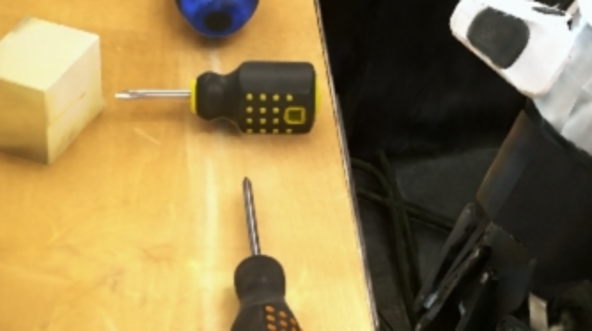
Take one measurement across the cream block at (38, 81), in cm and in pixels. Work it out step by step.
True size ≈ 6.8 cm
Edge pixels: (17, 155), (55, 23)
Apparent size = √((55 − 17)² + (155 − 23)²) = 137 px
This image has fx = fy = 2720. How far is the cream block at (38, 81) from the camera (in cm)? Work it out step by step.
Distance = focal length × true size ÷ apparent size = 2720 × 6.8 ÷ 137 = 135.0 cm
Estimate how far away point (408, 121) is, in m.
2.801
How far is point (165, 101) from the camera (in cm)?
132.0
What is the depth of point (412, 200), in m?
2.745
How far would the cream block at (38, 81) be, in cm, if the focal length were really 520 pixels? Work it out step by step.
Distance = focal length × true size ÷ apparent size = 520 × 6.8 ÷ 137 = 25.8 cm
